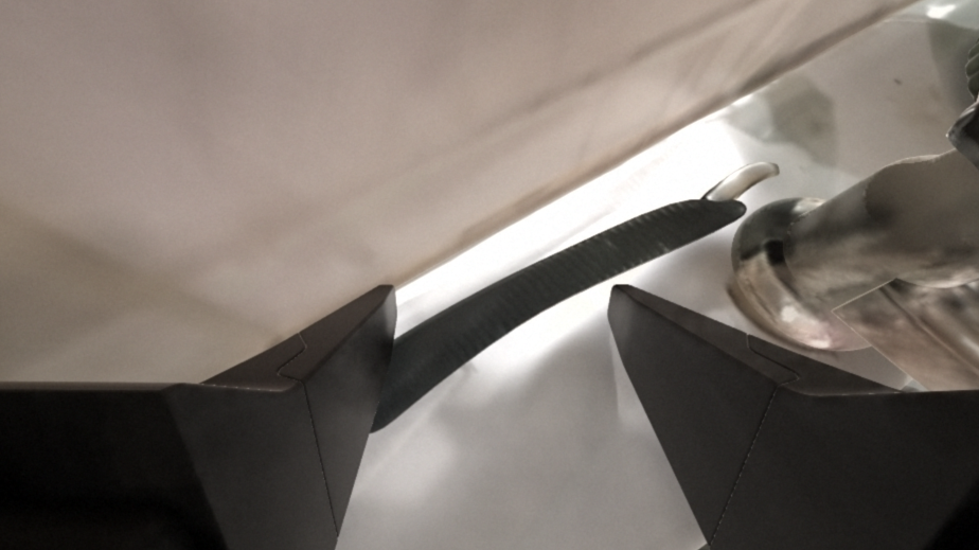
Measured sideways from the fingers, the position of the point at (710,114) is 76mm to the right.
Measured sideways from the fingers, the position of the point at (617,236) is 34mm to the right.
Measured sideways from the fingers, the position of the point at (894,75) is 142mm to the right.
The fingertips would draw level with the point at (894,75) after a forward move of 66mm.
To point straight at the point at (710,114), the robot's hand shifts in its camera picture up.
